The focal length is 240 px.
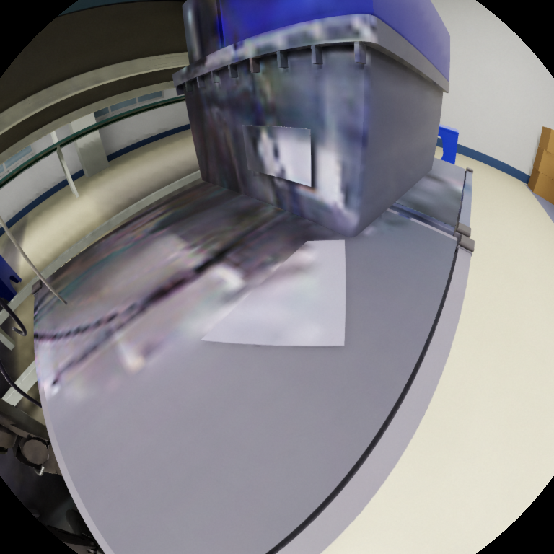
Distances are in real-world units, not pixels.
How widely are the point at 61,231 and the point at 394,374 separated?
236.4 centimetres

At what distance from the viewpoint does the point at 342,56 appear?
111 millimetres

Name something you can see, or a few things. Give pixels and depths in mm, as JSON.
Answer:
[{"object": "grey flat-topped furniture", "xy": [145, 392], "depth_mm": 120}, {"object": "grey crate", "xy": [316, 138], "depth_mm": 176}]

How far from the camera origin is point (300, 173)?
19.9 cm

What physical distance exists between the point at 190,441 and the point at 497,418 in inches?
29.62

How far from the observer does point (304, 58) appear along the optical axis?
130mm

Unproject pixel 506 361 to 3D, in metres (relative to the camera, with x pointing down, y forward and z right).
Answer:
(0.268, 0.454, 0.725)

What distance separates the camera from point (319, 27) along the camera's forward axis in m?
0.095

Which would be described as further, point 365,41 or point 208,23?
point 208,23

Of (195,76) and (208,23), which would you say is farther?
(195,76)

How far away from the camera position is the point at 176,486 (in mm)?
80

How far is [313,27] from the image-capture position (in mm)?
98

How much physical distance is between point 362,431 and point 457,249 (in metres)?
0.208

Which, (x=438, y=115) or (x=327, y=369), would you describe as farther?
(x=438, y=115)

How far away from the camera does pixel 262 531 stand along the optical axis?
63 mm

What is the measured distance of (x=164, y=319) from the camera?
0.531 feet

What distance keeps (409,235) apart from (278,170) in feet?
0.489

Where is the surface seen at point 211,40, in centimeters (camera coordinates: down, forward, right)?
(-26.9, 16.2, -7.4)
